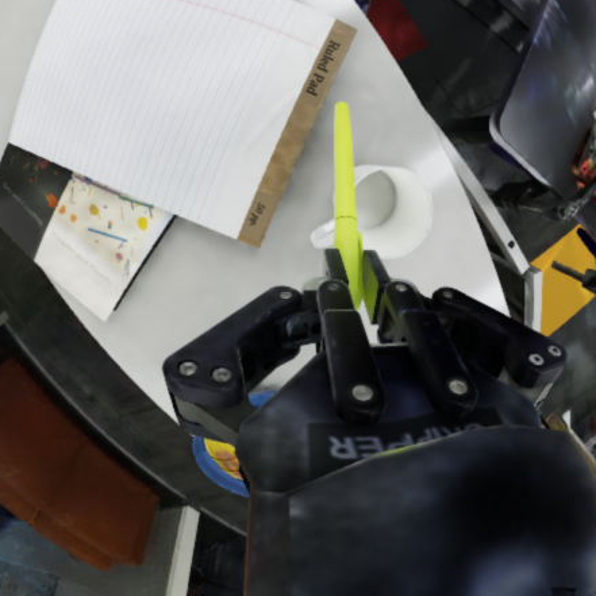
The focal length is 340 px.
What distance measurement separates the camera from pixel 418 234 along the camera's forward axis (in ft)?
0.839

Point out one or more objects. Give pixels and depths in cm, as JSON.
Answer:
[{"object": "yellow-green pen", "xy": [343, 180], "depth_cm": 17.2}, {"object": "black-white book", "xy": [84, 226], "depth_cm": 28.2}, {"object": "white notepad", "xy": [110, 73], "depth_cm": 21.6}]

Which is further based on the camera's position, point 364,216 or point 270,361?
point 364,216

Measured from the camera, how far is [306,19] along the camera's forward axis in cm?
20.8

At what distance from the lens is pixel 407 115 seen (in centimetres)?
27.6

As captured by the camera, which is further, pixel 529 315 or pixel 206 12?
pixel 529 315

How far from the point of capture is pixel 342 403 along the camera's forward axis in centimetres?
7.4

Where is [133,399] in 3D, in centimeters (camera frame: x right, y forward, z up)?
(-97.1, 178.0, -62.9)

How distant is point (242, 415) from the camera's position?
0.278 feet

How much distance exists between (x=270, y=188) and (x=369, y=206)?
102mm

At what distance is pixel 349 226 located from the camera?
6.53 inches

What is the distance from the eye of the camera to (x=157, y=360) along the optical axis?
1.263ft

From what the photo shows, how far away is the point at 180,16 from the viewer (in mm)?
198

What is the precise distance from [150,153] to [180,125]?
0.036 m

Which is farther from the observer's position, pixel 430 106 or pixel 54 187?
pixel 430 106

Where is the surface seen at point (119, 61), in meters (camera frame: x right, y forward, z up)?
(-0.161, 0.211, 0.200)

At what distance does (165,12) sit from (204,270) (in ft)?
0.839

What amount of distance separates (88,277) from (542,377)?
372 millimetres
